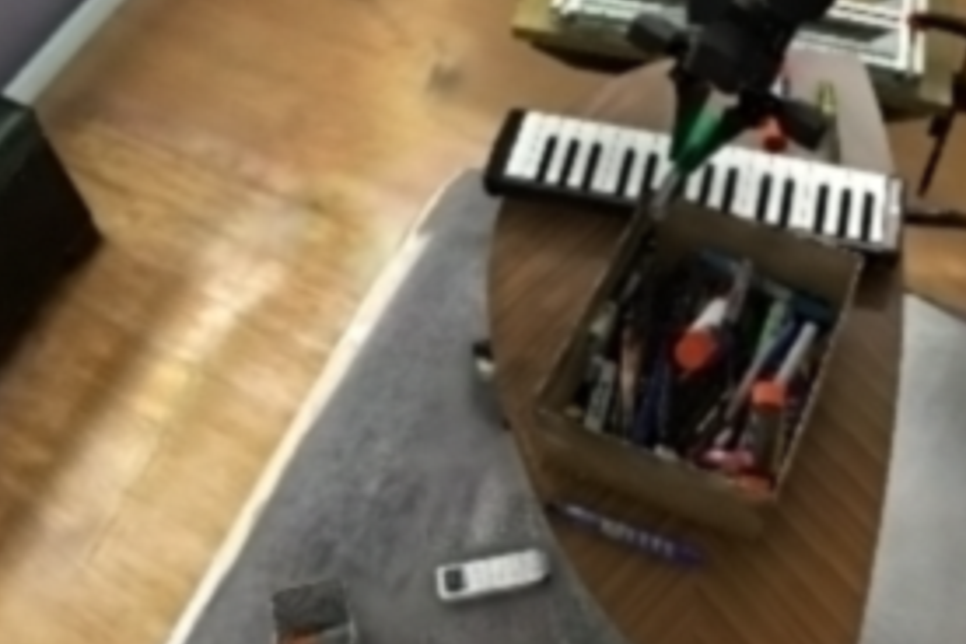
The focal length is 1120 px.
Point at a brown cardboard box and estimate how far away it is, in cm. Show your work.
Position in the image: (649, 481)
Opposite edges: (636, 496), (748, 217)
Size in pixels = sqrt((748 - 636)**2 + (496 - 217)**2) = 301 px
Real size ~ 25.5 cm
Depth = focal length * real size / size in pixels = 1120 * 25.5 / 301 = 94.9 cm
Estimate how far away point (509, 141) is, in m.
1.082
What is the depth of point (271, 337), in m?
2.112
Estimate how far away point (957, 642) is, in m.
1.147
